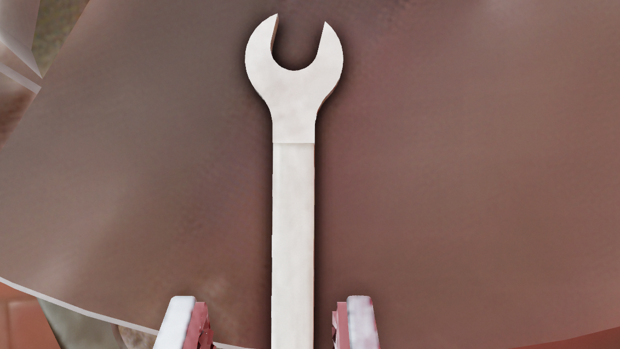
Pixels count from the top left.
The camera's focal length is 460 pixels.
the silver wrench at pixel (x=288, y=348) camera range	13.3 cm.
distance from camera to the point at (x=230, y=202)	14.0 cm.
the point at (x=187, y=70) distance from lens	14.1 cm.
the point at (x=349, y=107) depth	14.1 cm.
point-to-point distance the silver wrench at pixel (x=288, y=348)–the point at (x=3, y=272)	8.8 cm.
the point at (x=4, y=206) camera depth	14.0 cm.
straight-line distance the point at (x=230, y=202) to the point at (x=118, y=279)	4.0 cm.
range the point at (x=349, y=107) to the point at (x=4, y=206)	10.8 cm.
